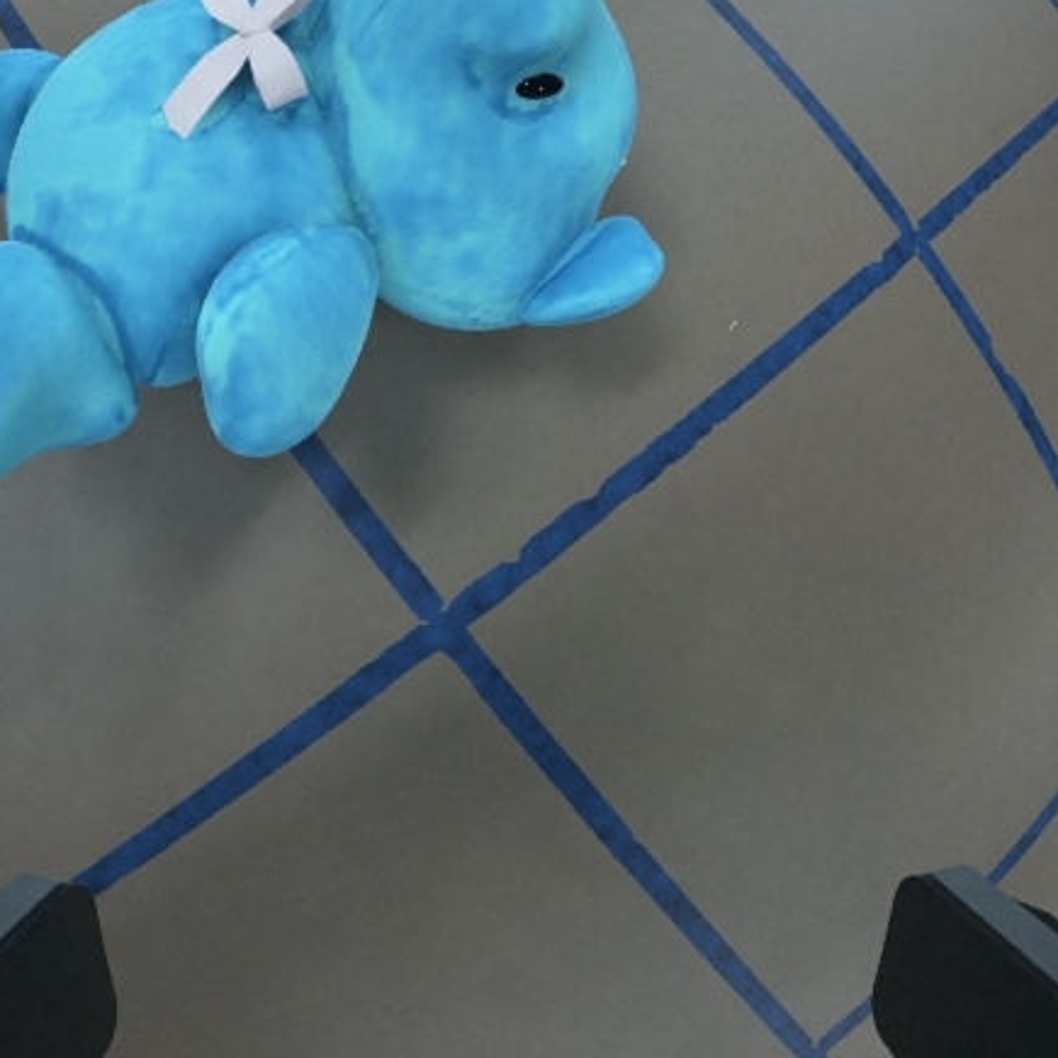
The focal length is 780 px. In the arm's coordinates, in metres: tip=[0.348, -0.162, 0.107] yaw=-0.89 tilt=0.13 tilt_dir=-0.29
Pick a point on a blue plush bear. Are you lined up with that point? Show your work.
Blue plush bear: at (378, 139)
Where the gripper would land: (425, 683)
Offset right in the picture ≈ -0.015 m
Offset up in the picture ≈ 0.133 m
Picture right, in the arm's axes = (cos(yaw), sin(yaw)) = (cos(-0.89), sin(-0.89)) = (0.629, -0.777)
Picture up, in the arm's axes = (-sin(yaw), cos(yaw)) = (0.777, 0.629)
Move = offset right · picture right + offset up · picture up = -0.015 · (0.629, -0.777) + 0.133 · (0.777, 0.629) = (0.094, 0.095) m
Goal = tip + move = (0.348, -0.162) + (0.094, 0.095) = (0.442, -0.067) m
Length of the move = √(0.094² + 0.095²) = 0.134 m
Lined up (within 0.02 m)? 0.134 ≥ 0.02, so no
